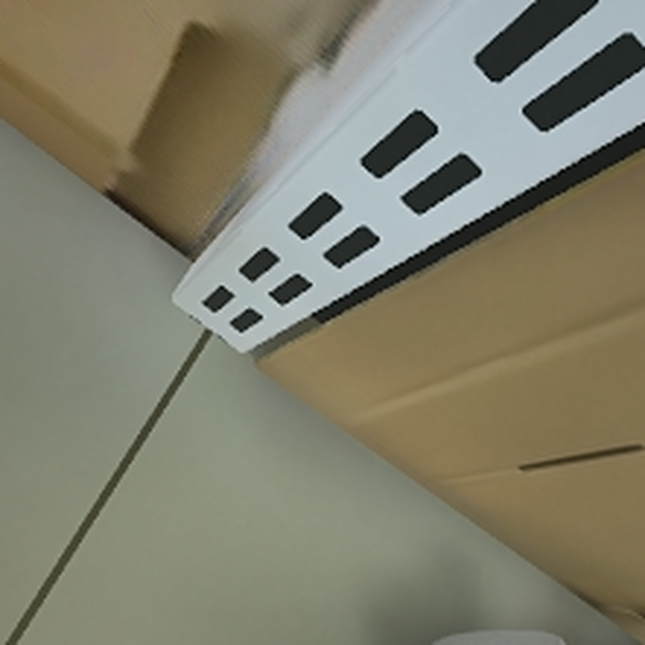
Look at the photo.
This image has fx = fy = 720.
pixel (319, 4) or pixel (316, 261) in front = pixel (319, 4)
pixel (229, 217) depth value (m) = 0.22
distant one of pixel (56, 141), pixel (494, 316) = pixel (56, 141)
pixel (284, 39) distance to camera (m) = 0.16
range to pixel (217, 191) (m) = 0.21
Euclidean distance pixel (316, 261) to pixel (56, 141) (m) = 0.10
Euclidean pixel (229, 217)–pixel (217, 191) (m) = 0.01
distance pixel (319, 4) to pixel (494, 316) (m) = 0.07
